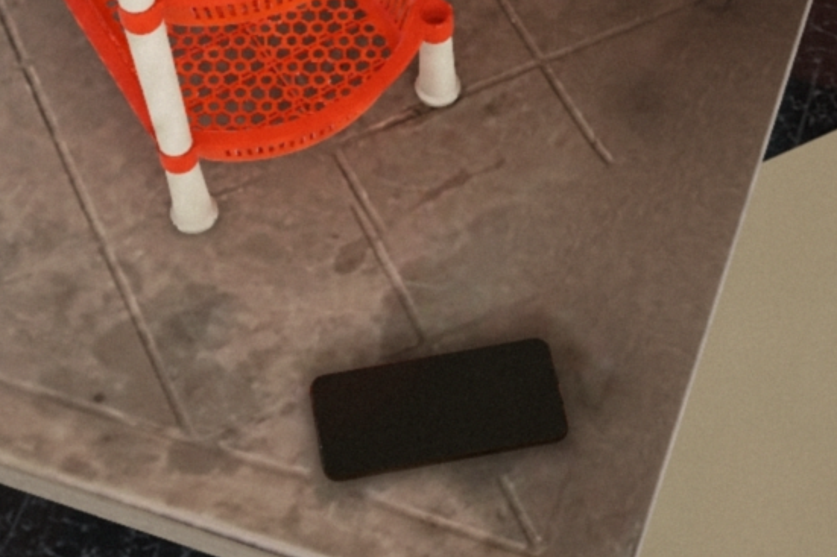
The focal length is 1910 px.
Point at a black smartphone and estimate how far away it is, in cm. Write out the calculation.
Location: (353, 445)
Opposite edges: (316, 431), (560, 388)
Size in the image = √((560 - 316)² + (431 - 388)²) = 248 px
Real size ≈ 16.3 cm
Distance from the camera = focal length · real size / size in the image = 1910 · 16.3 / 248 = 125.5 cm
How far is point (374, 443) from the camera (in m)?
1.239
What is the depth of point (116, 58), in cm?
130.3
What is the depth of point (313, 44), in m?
1.376
